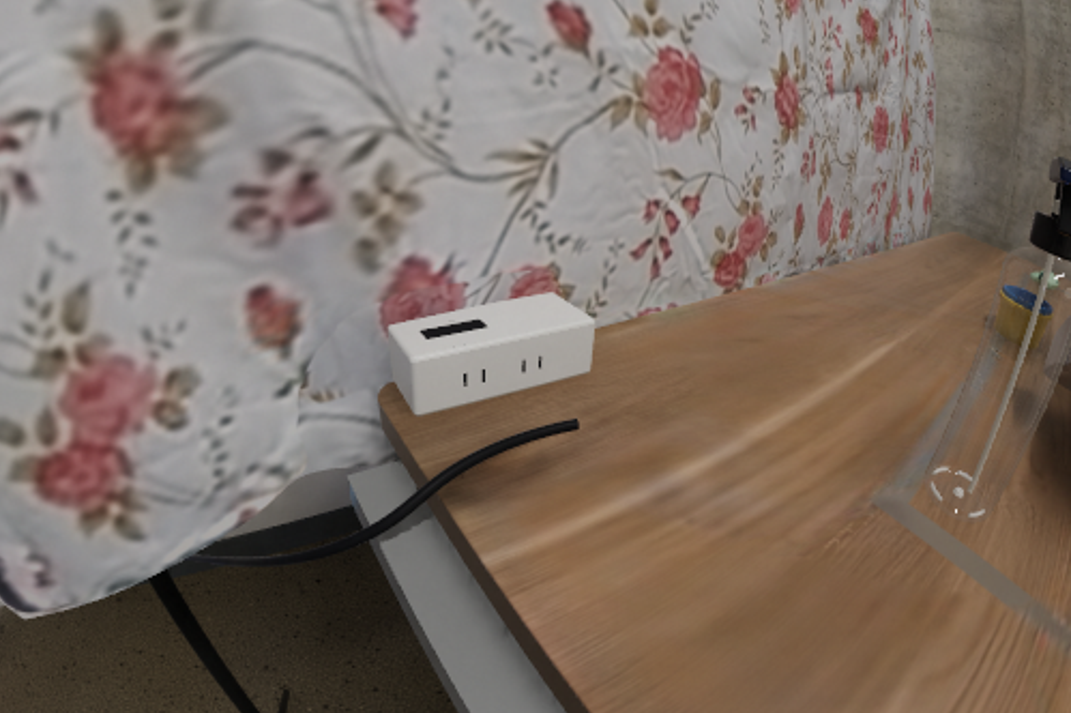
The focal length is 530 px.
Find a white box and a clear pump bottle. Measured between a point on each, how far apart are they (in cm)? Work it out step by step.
White box: at (544, 342), depth ≈ 33.1 cm
Clear pump bottle: at (1044, 312), depth ≈ 13.8 cm
Difference across the image ≈ 22.0 cm
Depth difference = 33.1 - 13.8 = 19.3 cm
Straight-line distance = √(difference across the image² + depth difference²) = √(22.0² + 19.3²) = 29.3 cm
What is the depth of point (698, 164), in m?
0.414
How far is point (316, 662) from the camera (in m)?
1.028
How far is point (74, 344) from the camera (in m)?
0.222
